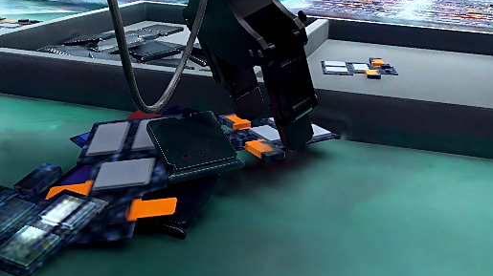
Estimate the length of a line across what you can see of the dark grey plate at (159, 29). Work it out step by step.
Physical size ~ 4.4 cm
Edge pixels: (141, 27), (179, 32)
Apparent size = sqrt((179 - 141)**2 + (32 - 27)**2) = 38 px
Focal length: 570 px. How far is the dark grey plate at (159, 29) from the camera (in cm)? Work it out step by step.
Depth = focal length * physical size / apparent size = 570 * 4.4 / 38 = 66.0 cm
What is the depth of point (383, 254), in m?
0.25
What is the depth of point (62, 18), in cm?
58.9
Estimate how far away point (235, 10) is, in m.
0.28
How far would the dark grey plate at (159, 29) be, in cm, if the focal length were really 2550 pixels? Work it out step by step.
Depth = focal length * physical size / apparent size = 2550 * 4.4 / 38 = 295.3 cm
